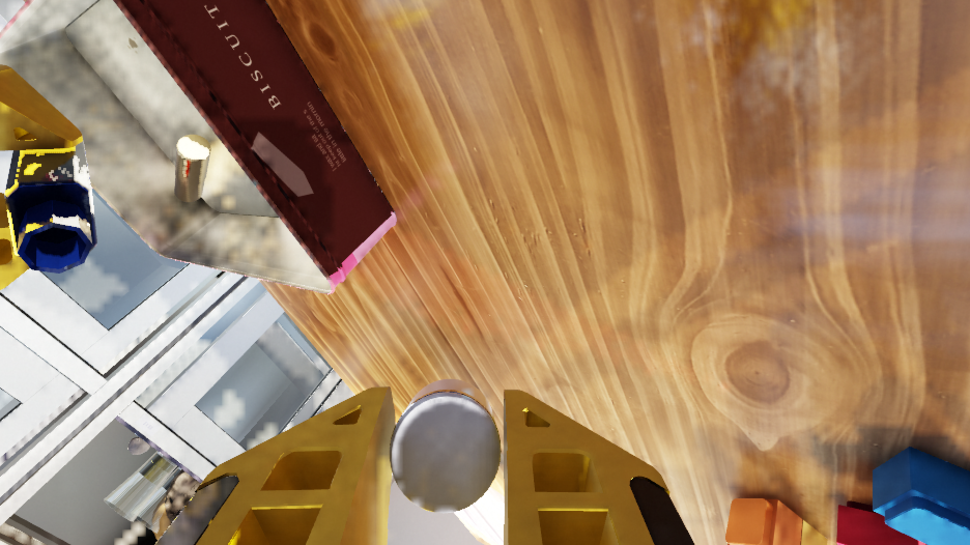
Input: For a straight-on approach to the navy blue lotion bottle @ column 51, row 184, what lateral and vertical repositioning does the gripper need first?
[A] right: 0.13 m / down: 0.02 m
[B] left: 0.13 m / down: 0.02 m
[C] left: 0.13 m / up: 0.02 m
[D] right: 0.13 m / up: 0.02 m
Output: C
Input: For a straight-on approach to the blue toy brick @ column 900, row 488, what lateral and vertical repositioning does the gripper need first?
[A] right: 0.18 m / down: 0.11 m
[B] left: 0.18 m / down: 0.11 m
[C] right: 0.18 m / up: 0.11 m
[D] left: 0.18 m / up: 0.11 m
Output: A
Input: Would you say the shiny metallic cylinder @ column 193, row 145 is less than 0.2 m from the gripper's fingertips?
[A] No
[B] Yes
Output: A
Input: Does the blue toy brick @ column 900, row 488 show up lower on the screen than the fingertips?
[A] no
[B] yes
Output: B
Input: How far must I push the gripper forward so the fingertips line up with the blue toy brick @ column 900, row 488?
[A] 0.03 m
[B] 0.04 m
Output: B
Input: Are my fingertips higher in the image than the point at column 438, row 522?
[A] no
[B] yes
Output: B
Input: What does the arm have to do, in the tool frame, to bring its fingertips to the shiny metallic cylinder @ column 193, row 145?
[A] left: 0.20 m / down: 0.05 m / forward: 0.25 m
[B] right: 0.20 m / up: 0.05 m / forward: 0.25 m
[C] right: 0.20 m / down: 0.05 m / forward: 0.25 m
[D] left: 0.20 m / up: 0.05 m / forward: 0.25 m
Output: A
